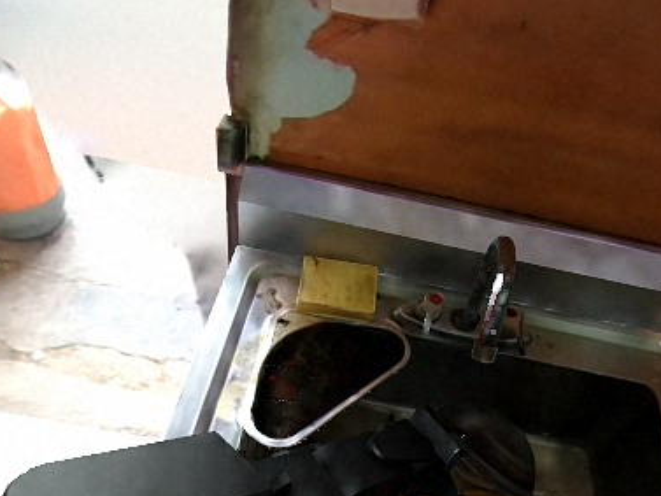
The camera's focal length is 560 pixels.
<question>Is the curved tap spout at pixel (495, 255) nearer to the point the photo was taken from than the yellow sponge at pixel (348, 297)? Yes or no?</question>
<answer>yes</answer>
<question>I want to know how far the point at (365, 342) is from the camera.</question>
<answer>~71.6 centimeters</answer>
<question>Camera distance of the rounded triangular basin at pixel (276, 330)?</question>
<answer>~68.5 centimeters</answer>
